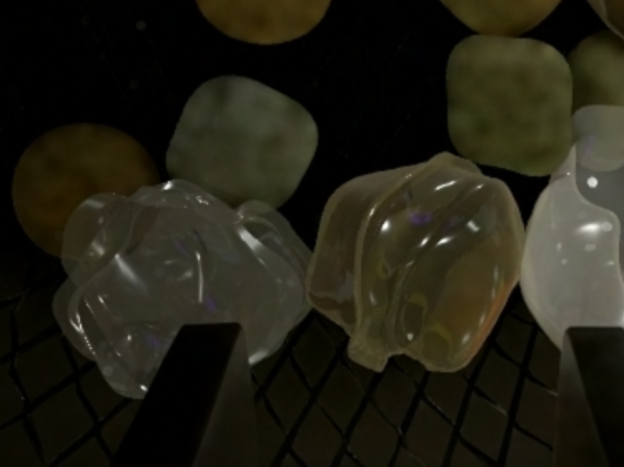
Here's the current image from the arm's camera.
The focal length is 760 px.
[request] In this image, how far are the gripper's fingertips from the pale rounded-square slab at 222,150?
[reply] 59 millimeters
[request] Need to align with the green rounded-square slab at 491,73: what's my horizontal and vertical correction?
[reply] right by 15 millimeters and up by 28 millimeters
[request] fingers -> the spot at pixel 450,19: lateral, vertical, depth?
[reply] right by 8 millimeters, up by 36 millimeters and forward by 62 millimeters
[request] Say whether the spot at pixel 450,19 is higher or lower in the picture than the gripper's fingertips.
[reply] higher
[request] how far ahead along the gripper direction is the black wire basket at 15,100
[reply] 51 millimeters
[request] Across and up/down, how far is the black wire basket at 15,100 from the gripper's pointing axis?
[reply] left by 67 millimeters and up by 24 millimeters
